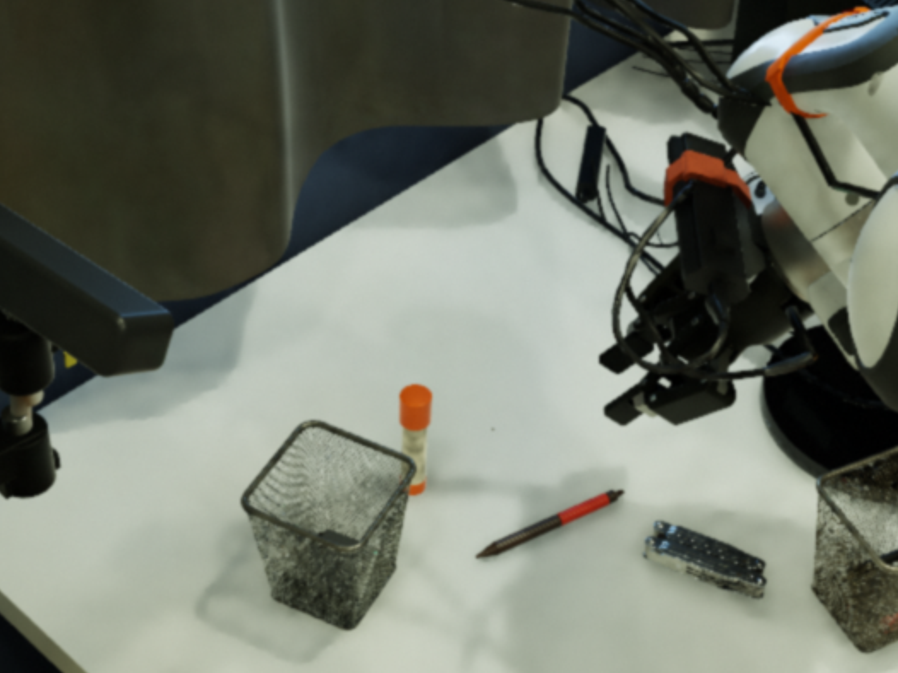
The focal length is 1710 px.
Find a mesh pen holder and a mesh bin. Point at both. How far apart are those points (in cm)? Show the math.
Mesh pen holder: at (852, 596), depth ~ 128.9 cm
Mesh bin: at (323, 581), depth ~ 123.6 cm
Offset in the image plane ~ 39.1 cm
Depth offset = 128.9 - 123.6 = 5.3 cm
Distance = sqrt(offset in the image plane**2 + depth offset**2) = sqrt(39.1**2 + 5.3**2) = 39.5 cm
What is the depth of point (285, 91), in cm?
127.9
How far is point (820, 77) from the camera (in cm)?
87.1
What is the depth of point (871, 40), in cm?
83.2
